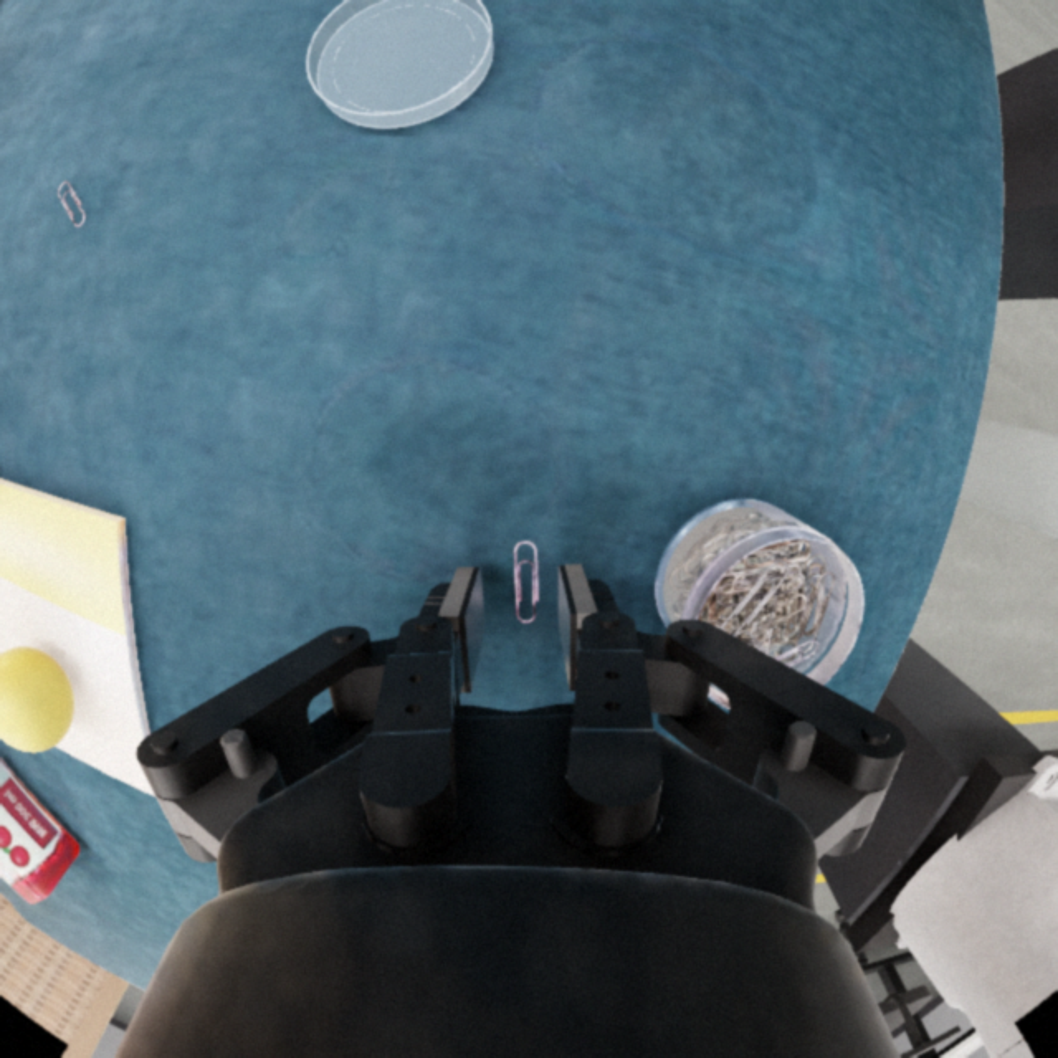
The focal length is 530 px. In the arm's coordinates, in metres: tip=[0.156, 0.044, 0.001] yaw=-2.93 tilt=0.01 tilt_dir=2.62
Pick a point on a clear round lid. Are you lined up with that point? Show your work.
Clear round lid: pixel (404, 80)
Going straight down, the gripper lands at: (520, 584)
Offset right in the image ≈ -0.034 m
Offset up in the image ≈ 0.168 m
Image right, in the arm's axes = (cos(yaw), sin(yaw)) = (cos(-2.93), sin(-2.93)) = (-0.978, -0.210)
Image up, in the arm's axes = (-sin(yaw), cos(yaw)) = (0.210, -0.978)
Move = offset right · image right + offset up · image up = -0.034 · (-0.978, -0.210) + 0.168 · (0.210, -0.978) = (0.069, -0.157) m
Goal = tip + move = (0.156, 0.044) + (0.069, -0.157) = (0.225, -0.113) m
Length of the move = √(0.069² + (-0.157)²) = 0.171 m
Lined up (within 0.02 m)? 0.171 ≥ 0.02, so no
